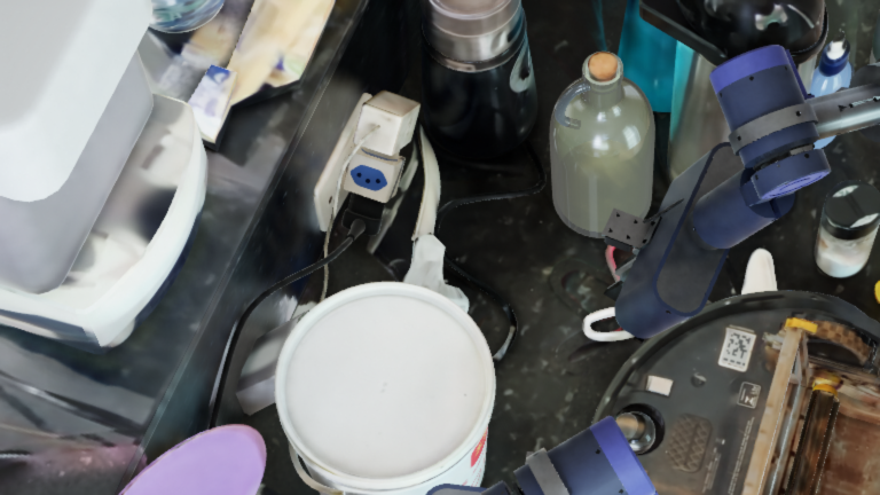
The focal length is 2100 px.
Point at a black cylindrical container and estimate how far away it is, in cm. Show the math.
Position in the image: (471, 61)
Opposite edges: (421, 80), (533, 76)
Size in pixels = √((533 - 421)² + (80 - 76)²) = 112 px
Physical size ≈ 10.7 cm
Depth = focal length × physical size / size in pixels = 2100 × 10.7 / 112 = 200.6 cm
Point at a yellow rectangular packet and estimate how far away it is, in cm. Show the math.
Position in the image: (277, 42)
Opposite edges: (239, 36), (309, 65)
Size in pixels = √((309 - 239)² + (65 - 36)²) = 76 px
Physical size ≈ 6.8 cm
Depth = focal length × physical size / size in pixels = 2100 × 6.8 / 76 = 187.9 cm
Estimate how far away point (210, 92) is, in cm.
182.4
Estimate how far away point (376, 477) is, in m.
1.73
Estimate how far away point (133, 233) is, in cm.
168.2
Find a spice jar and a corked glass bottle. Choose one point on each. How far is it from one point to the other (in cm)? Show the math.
Spice jar: at (849, 265), depth ≈ 195.3 cm
Corked glass bottle: at (604, 146), depth ≈ 188.4 cm
Difference across the image ≈ 25.7 cm
Depth difference = 195.3 - 188.4 = 6.9 cm
Straight-line distance = √(difference across the image² + depth difference²) = √(25.7² + 6.9²) = 26.6 cm
